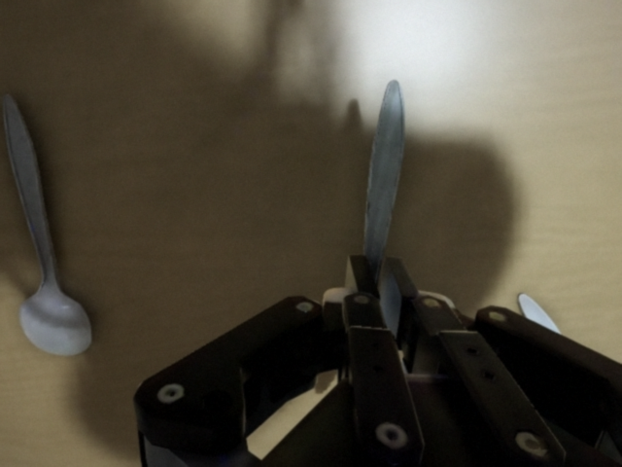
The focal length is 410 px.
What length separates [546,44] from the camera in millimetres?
182

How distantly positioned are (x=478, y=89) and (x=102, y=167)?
18.4cm

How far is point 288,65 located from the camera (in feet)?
0.61

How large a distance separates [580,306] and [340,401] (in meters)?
0.20

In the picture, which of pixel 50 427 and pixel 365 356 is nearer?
pixel 365 356

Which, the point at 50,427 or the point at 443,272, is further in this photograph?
the point at 50,427

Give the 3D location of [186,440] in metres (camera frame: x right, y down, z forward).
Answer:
(-0.025, 0.041, 0.080)

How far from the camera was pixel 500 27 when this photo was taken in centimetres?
18.0

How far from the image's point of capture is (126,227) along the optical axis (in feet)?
0.69

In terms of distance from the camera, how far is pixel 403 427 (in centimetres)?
7.5

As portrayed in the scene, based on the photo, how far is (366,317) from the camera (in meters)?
0.12

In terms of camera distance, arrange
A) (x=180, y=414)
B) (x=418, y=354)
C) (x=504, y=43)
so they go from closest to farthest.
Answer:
(x=180, y=414), (x=418, y=354), (x=504, y=43)

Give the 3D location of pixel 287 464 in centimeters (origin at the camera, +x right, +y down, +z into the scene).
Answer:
(-0.4, 4.2, 7.4)

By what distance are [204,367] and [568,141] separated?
0.643 ft

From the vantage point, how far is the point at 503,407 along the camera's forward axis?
0.268 feet

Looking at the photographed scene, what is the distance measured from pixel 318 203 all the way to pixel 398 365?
0.12 metres

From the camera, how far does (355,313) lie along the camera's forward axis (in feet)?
0.39
